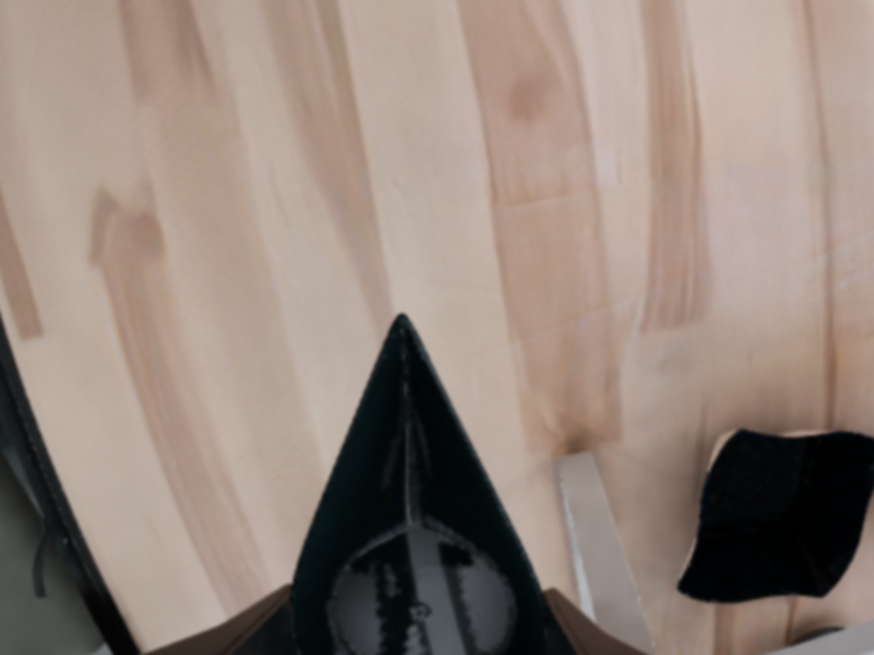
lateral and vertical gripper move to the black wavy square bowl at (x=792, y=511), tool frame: Right: 16.8 centimetres and down: 1.9 centimetres
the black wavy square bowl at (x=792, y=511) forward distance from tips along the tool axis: 18.2 centimetres
